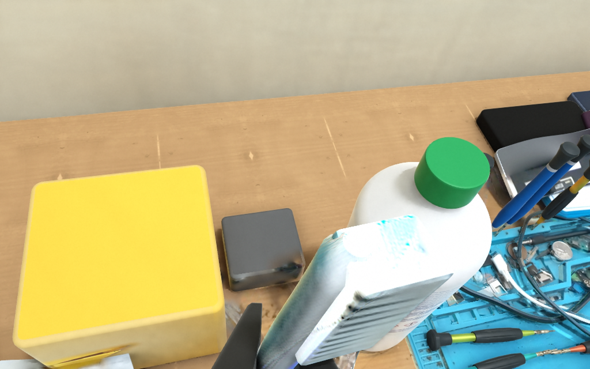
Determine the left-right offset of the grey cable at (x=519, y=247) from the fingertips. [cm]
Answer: 23.7 centimetres right
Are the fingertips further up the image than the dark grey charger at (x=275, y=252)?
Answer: Nope
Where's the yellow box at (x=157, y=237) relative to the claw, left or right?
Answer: Left
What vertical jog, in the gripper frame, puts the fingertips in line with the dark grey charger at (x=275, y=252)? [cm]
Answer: 15.6 centimetres down
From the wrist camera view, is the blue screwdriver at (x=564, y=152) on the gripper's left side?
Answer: Nope
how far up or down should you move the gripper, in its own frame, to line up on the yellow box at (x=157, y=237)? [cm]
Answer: 9.6 centimetres down
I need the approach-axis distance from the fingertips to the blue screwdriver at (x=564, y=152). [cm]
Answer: About 21.5 centimetres
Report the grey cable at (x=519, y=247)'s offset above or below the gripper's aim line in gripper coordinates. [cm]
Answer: 18.4 centimetres down
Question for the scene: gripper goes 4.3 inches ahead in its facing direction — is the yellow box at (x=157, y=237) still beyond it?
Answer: Yep
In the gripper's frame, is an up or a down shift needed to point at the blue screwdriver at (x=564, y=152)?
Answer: Down
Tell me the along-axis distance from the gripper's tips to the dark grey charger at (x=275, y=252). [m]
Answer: About 0.230 metres
